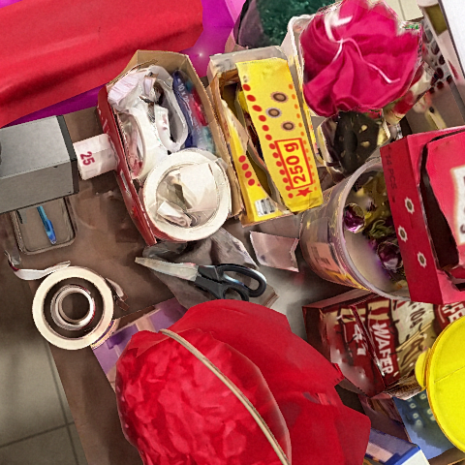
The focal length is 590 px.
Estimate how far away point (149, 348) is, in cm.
68.4
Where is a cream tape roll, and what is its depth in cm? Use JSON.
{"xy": [82, 342], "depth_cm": 74.0}
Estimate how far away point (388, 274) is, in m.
0.72
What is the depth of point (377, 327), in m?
0.75
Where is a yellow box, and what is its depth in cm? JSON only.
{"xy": [245, 128], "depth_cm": 75.0}
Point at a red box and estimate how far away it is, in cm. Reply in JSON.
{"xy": [439, 235], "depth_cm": 66.1}
